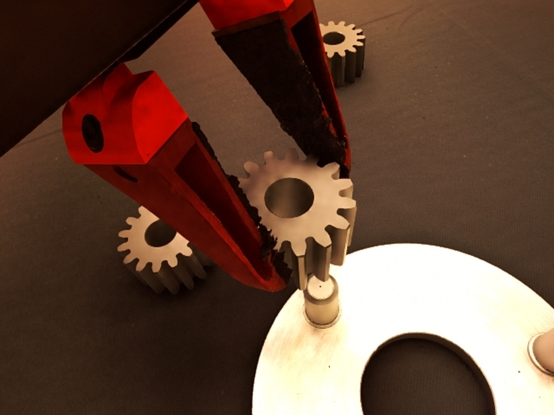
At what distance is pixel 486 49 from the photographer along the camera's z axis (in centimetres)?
27.6

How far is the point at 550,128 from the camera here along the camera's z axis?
22.8 cm

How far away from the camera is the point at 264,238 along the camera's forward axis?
104mm

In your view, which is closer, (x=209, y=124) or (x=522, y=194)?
(x=522, y=194)

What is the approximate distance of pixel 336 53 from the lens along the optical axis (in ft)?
0.834

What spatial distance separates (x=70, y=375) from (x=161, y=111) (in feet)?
0.528

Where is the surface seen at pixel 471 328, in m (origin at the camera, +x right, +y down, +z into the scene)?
(0.082, 0.051, 0.162)

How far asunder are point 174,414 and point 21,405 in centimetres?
7.0

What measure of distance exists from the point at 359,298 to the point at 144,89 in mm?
137

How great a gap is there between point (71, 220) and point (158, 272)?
0.089 m

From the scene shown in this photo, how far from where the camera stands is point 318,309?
0.155 meters

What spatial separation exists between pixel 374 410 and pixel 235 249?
0.106 metres

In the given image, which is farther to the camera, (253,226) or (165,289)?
(165,289)

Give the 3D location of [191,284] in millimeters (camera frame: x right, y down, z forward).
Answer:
(-42, 38, 195)

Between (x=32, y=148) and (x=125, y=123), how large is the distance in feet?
0.814

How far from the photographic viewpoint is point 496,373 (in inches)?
5.96

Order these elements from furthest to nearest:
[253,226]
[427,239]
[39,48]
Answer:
[427,239], [253,226], [39,48]

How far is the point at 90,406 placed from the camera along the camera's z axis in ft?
0.565

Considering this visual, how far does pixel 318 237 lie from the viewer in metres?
0.114

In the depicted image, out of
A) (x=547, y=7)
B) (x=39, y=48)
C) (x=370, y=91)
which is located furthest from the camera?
(x=547, y=7)

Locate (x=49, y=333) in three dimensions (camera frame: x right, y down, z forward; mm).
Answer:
(-110, 61, 194)

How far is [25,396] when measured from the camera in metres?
0.178
